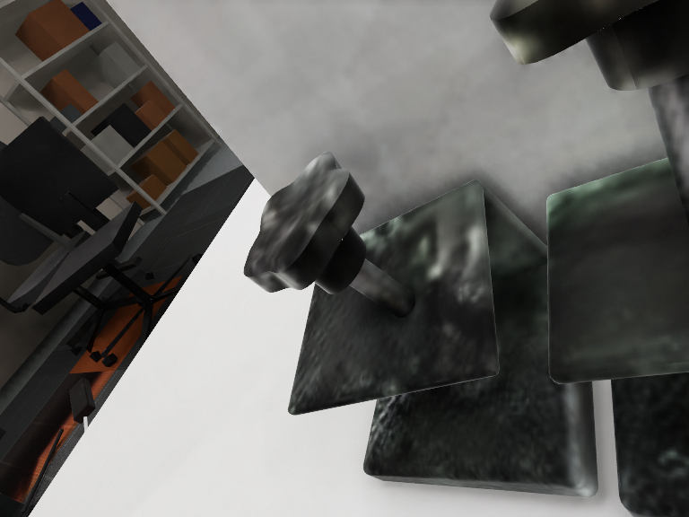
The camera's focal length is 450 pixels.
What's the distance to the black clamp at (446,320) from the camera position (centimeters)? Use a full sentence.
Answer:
Seen from the camera, the black clamp at (446,320) lies at a depth of 14.6 cm.
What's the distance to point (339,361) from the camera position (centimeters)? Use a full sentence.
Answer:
The distance from the camera to point (339,361) is 17.2 cm.
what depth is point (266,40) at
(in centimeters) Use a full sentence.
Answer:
From the lens, point (266,40) is about 16.3 cm away.
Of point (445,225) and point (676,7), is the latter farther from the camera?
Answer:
No
